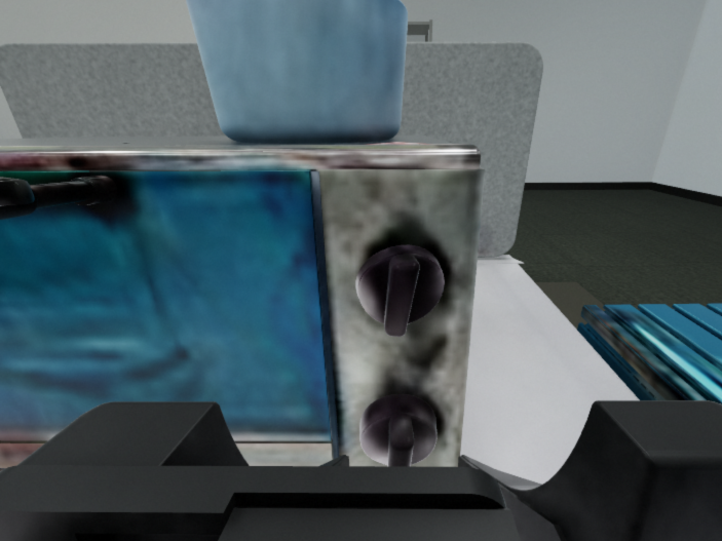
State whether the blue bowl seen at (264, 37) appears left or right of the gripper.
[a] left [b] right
a
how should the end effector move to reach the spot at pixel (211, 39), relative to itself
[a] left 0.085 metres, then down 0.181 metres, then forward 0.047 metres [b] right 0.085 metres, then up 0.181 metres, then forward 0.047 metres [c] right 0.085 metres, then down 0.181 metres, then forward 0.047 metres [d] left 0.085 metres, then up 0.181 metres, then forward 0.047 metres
d
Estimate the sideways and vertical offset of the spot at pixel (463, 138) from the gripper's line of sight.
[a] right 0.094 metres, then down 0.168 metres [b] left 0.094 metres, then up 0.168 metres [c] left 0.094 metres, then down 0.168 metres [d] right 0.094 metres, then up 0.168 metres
d
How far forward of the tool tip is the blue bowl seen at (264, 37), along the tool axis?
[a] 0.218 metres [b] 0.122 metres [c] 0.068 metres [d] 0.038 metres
d
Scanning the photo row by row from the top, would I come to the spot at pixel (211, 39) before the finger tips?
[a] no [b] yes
b
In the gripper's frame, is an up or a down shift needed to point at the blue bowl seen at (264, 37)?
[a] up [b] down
a
